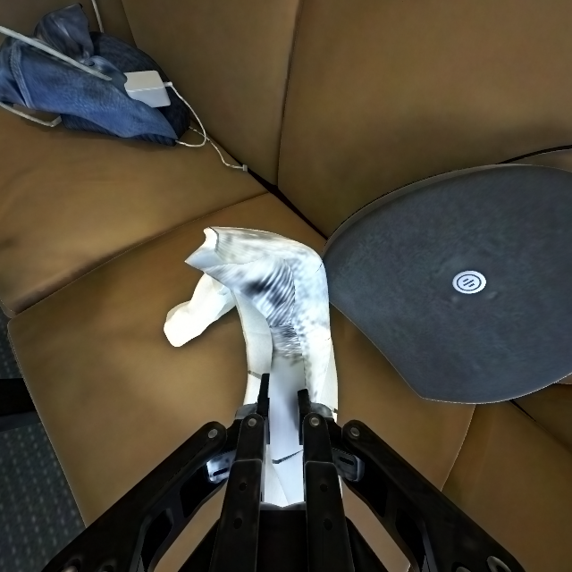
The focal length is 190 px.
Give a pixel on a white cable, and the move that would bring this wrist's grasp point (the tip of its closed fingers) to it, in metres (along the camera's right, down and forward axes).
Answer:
[196,146], offset (-0.215, -0.409, 0.315)

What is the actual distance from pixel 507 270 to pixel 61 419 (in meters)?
0.475

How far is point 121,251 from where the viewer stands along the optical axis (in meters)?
0.336

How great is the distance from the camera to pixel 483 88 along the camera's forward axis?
0.551 ft

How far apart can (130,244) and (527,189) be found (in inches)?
19.50

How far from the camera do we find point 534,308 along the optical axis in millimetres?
149

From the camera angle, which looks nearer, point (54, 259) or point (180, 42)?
point (54, 259)

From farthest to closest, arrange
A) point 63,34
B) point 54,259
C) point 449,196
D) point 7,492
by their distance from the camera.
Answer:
1. point 7,492
2. point 63,34
3. point 54,259
4. point 449,196

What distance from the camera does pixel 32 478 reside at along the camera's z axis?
51.0 centimetres

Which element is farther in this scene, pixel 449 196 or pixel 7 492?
pixel 7 492

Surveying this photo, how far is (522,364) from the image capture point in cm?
16.5

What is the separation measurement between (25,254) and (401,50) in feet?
1.842

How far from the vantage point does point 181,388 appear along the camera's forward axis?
23.2 centimetres

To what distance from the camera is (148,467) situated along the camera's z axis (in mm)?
206

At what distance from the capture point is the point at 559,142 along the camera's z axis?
0.158 metres

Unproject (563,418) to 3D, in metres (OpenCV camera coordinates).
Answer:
(0.399, 0.191, 0.274)

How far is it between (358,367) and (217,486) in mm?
243

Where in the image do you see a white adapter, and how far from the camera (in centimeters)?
(138, 82), 36.5 centimeters

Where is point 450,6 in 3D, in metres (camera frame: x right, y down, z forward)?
(0.139, -0.235, 0.161)
